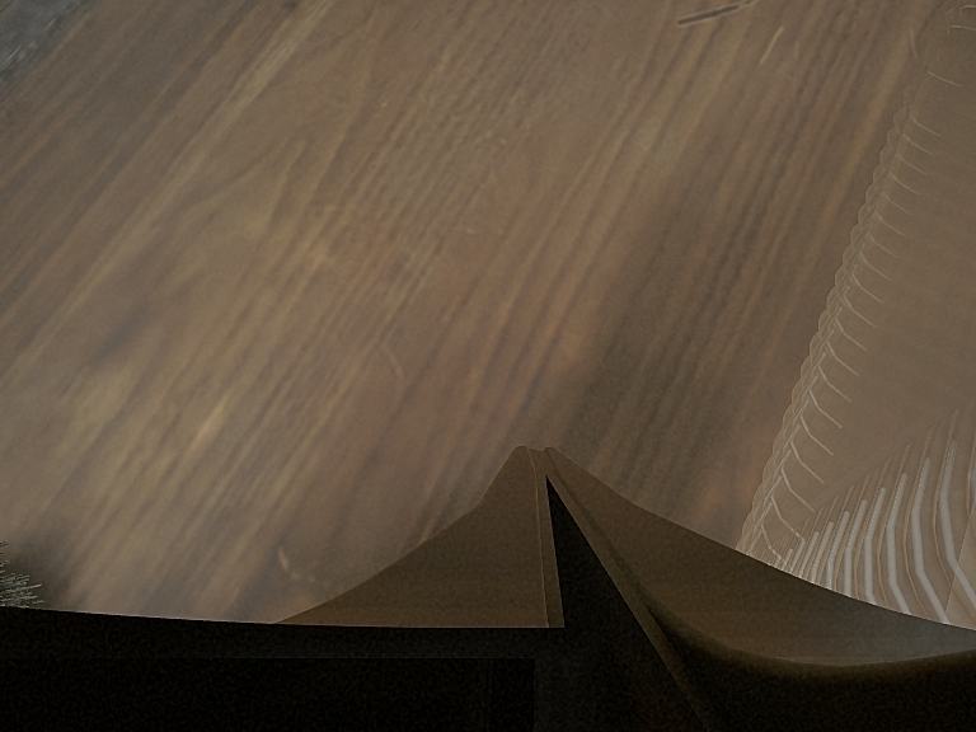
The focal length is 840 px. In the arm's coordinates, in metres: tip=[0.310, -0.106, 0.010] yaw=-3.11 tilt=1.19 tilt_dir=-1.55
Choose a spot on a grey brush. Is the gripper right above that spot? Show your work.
Grey brush: pixel (4, 599)
Going straight down, the gripper lands at: (505, 579)
Gap right in the image ≈ -0.105 m
Gap up in the image ≈ -0.009 m
Image right, in the arm's axes = (cos(yaw), sin(yaw)) = (cos(-3.11), sin(-3.11)) = (-1.000, -0.032)
Image up, in the arm's axes = (-sin(yaw), cos(yaw)) = (0.032, -1.000)
Move = gap right × image right + gap up × image up = -0.105 × (-1.000, -0.032) + (-0.009) × (0.032, -1.000) = (0.105, 0.012) m
Target = tip + move = (0.310, -0.106) + (0.105, 0.012) = (0.415, -0.094) m
Distance to move = √(0.105² + 0.012²) = 0.106 m
Lined up (within 0.02 m)? 0.106 ≥ 0.02, so no
